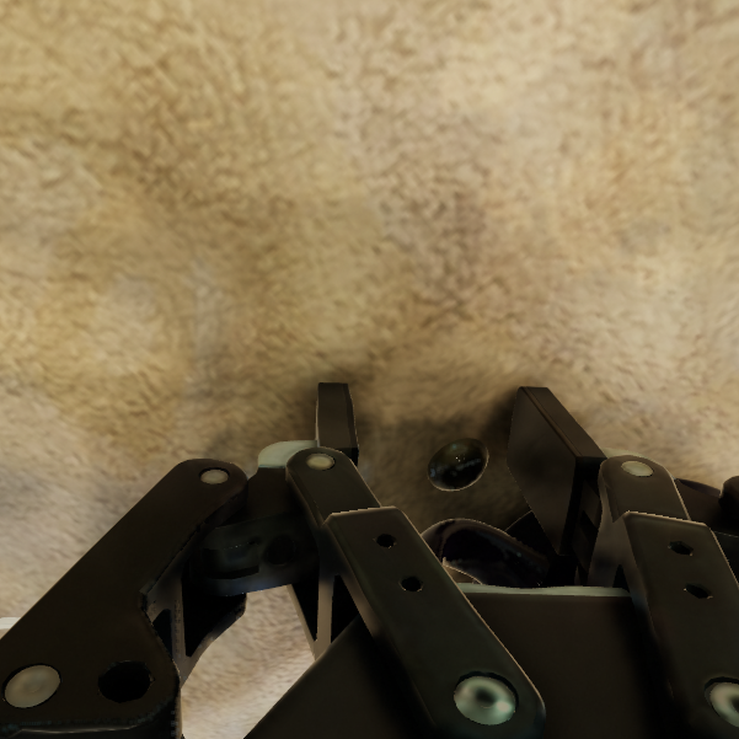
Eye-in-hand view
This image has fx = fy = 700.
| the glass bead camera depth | 0.172 m |
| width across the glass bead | 0.016 m |
